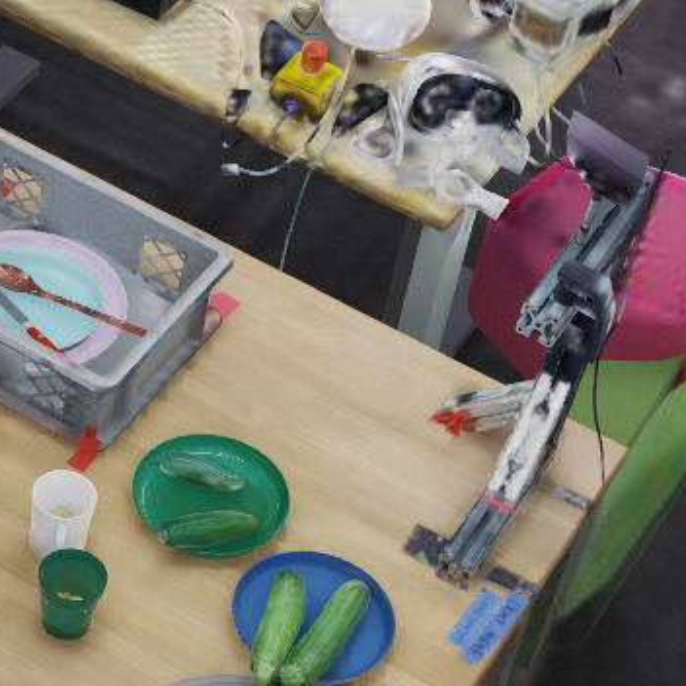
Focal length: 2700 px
1. Would a 0.5 feet slot accommodate the dark green cup at (59, 618) widthwise? Return a boolean.
true
2. Need to know how long the dark green cup at (59, 618) is before moving on. I need it in feet.
0.3
